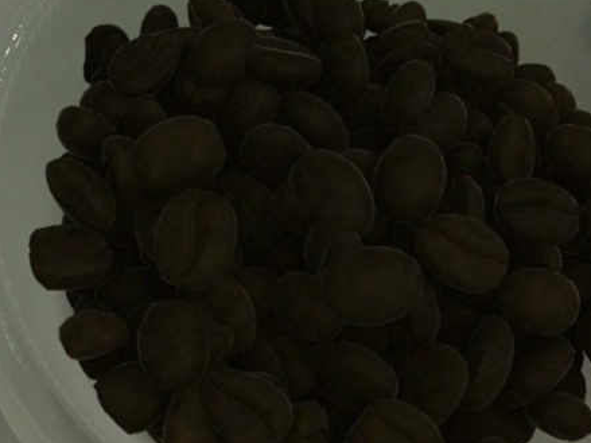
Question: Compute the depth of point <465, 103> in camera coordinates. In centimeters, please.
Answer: 8.6

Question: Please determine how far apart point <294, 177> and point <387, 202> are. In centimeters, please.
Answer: 1.1

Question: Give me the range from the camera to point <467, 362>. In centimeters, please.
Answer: 6.9

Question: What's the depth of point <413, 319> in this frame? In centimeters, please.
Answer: 6.9

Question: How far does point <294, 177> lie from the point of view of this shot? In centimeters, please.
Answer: 7.2

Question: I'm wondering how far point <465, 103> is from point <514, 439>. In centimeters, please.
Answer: 4.4

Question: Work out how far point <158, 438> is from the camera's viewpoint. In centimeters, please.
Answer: 7.2

